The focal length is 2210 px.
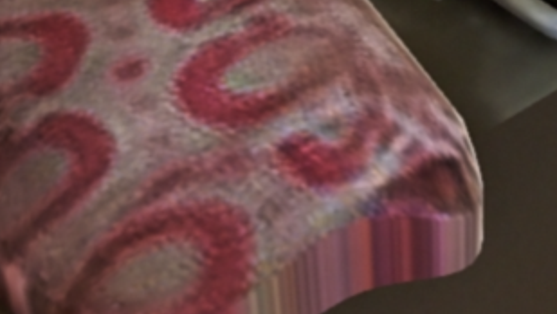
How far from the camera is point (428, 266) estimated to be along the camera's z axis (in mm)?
571

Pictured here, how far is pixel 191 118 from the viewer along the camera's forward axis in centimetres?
56.1

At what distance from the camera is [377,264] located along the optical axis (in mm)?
567

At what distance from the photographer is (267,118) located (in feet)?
1.84

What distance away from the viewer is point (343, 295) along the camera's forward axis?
22.44 inches

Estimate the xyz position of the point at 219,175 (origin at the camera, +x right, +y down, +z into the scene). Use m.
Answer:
(-0.015, 0.005, 0.550)

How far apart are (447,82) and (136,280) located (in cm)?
13.0

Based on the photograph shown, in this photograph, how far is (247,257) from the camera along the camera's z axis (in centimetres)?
54.3

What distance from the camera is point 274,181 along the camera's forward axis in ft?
1.80

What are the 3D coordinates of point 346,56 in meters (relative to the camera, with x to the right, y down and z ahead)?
(0.018, -0.026, 0.575)

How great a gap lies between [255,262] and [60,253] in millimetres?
49

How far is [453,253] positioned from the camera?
22.44 inches

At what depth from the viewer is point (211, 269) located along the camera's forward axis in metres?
0.54

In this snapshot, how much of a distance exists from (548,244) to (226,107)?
0.15 meters

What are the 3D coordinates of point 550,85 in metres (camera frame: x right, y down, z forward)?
(0.076, -0.020, 0.622)
